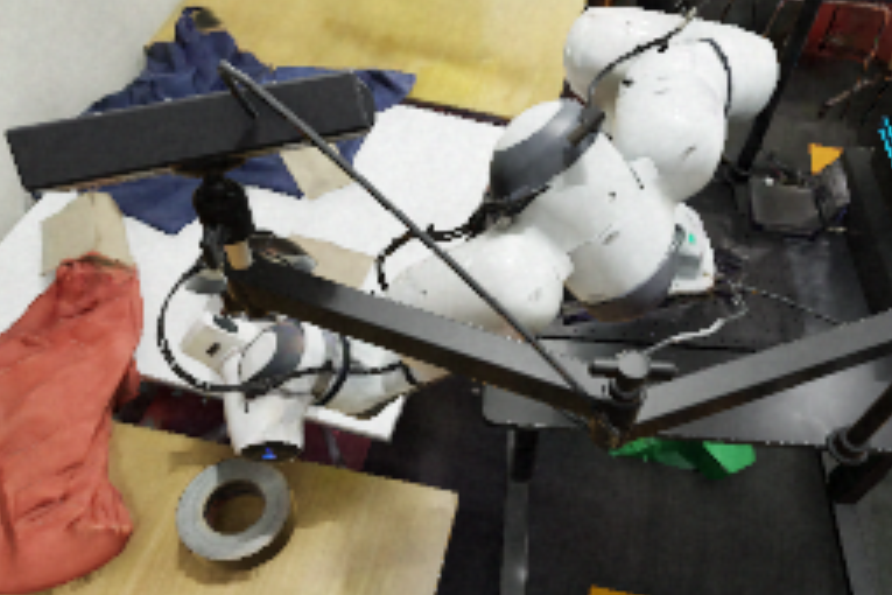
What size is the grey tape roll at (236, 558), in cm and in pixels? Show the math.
Actual span ≈ 15.6 cm
Edge pixels: (199, 474), (279, 554)
Apparent span = √((279 − 199)² + (554 − 474)²) = 113 px
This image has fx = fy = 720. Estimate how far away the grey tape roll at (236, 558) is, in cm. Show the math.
Distance = focal length × actual span / apparent span = 720 × 15.6 / 113 = 99.4 cm
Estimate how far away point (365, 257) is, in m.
1.290
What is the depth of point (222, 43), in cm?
156.0
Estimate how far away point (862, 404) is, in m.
1.089
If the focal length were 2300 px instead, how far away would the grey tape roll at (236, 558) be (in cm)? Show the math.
Distance = focal length × actual span / apparent span = 2300 × 15.6 / 113 = 317.5 cm
